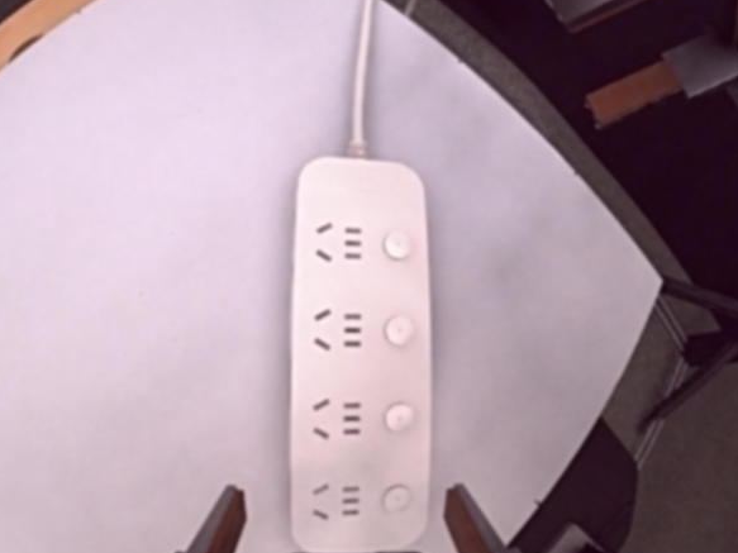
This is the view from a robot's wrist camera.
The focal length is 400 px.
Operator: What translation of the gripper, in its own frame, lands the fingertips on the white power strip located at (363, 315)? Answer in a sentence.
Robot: Shift 0.9 cm right, 6.6 cm up and 5.8 cm forward.
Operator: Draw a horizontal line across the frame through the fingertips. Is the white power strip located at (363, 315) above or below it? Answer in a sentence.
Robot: The white power strip located at (363, 315) appears above the fingertips in the frame.
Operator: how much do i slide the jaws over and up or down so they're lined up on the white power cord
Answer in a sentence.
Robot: It needs 1.8 cm right and 26.6 cm up.
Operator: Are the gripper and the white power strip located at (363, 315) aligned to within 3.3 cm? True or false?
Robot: false
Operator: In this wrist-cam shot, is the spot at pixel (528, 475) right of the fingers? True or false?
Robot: true
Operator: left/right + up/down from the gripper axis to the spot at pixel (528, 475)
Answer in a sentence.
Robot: The alignment correction needed for the spot at pixel (528, 475) in gripper coordinates is 11.7 cm right and 4.7 cm down.
